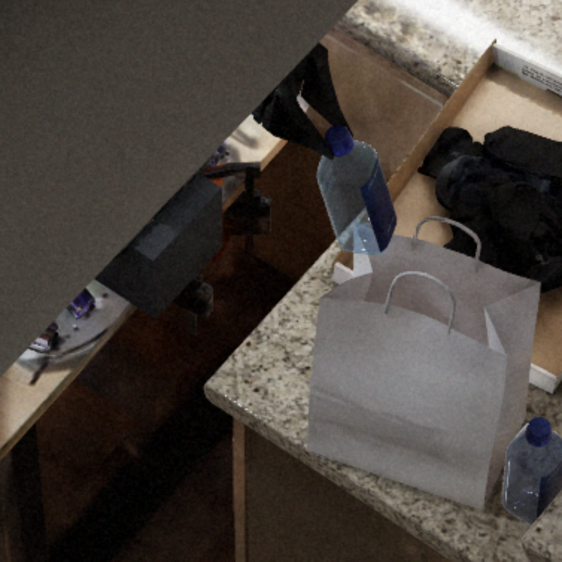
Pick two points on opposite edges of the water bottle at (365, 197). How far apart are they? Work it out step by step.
Actual size ≈ 7.4 cm
Opposite edges: (326, 210), (388, 190)
Apparent size = √((388 - 326)² + (210 - 190)²) = 65 px
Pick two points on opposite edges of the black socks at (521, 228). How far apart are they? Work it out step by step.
Actual size ≈ 7.3 cm
Opposite edges: (495, 247), (542, 214)
Apparent size = √((542 - 495)² + (247 - 214)²) = 57 px
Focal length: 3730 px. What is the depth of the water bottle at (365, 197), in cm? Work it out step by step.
Distance = focal length × actual size / apparent size = 3730 × 7.4 / 65 = 424.6 cm
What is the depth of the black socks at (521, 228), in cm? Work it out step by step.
Distance = focal length × actual size / apparent size = 3730 × 7.3 / 57 = 477.7 cm
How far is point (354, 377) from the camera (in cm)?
438.6
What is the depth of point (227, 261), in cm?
575.5
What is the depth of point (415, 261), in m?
4.38
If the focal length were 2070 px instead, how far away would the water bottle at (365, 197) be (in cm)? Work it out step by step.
Distance = focal length × actual size / apparent size = 2070 × 7.4 / 65 = 235.7 cm
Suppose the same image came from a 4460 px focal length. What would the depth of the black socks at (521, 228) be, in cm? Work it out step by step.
Distance = focal length × actual size / apparent size = 4460 × 7.3 / 57 = 571.2 cm
